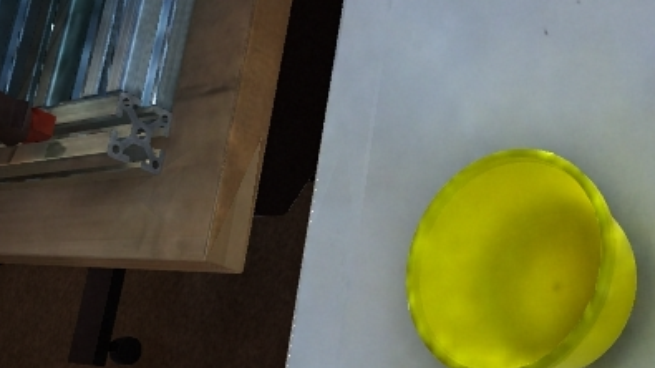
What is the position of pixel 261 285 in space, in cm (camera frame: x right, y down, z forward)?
(-11.0, 17.0, 161.4)

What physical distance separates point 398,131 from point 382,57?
32 millimetres

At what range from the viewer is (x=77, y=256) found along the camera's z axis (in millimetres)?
585

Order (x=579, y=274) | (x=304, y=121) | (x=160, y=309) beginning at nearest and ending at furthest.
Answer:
(x=579, y=274), (x=304, y=121), (x=160, y=309)

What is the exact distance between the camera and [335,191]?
0.335 m

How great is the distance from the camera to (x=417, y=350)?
0.292 meters

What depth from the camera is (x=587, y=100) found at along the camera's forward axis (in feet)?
0.911

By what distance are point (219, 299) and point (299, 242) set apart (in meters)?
0.193

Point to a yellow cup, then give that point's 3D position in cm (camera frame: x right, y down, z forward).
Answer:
(503, 287), at (5.0, 2.9, 27.1)

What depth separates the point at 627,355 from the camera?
247 millimetres

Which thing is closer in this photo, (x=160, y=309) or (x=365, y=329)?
(x=365, y=329)

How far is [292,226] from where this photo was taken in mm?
1607

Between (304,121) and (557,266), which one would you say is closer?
(557,266)

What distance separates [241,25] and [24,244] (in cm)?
20.9

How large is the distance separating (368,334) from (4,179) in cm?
40.5

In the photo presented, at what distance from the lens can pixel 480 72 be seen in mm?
308

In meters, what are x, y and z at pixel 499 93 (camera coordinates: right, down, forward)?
(0.054, -0.028, 0.300)

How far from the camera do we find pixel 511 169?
0.252 m
